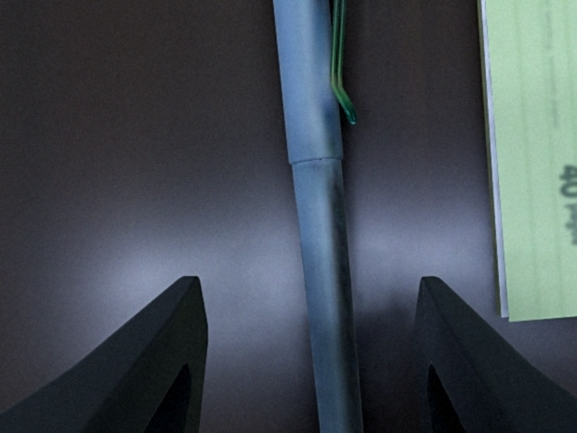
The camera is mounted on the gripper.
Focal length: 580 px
Query: Does the spot at pixel <230, 347> fall at a range of less than 20 centimetres from the camera?
a. Yes
b. No
Result: a
Query: Find the depth of the spot at pixel <330, 308>.
a. 22.1 centimetres
b. 13.8 centimetres
c. 35.2 centimetres
Result: b
Query: Estimate, in the real 3D scene, the distance from the spot at pixel <502, 362> to the pen at <322, 299>.
a. 7.6 centimetres
b. 4.2 centimetres
Result: a
Query: Does the spot at pixel <502, 362> appear closer to the camera than the spot at pixel <286, 38> in this picture?
a. Yes
b. No
Result: a
Query: depth from camera for the spot at pixel <460, 62>
a. 14.9 centimetres
b. 24.6 centimetres
Result: a
Query: How far from the camera would you say the pen at <322, 299> is?
a. 13.9 centimetres
b. 8.1 centimetres
Result: a
Query: Given 40 centimetres, is the spot at pixel <14, 234> nearer the camera than that?
a. Yes
b. No
Result: a
Query: Estimate how far from the lens the spot at pixel <243, 224> is.
a. 32.5 centimetres
b. 22.4 centimetres
c. 15.5 centimetres
d. 47.1 centimetres
Result: c
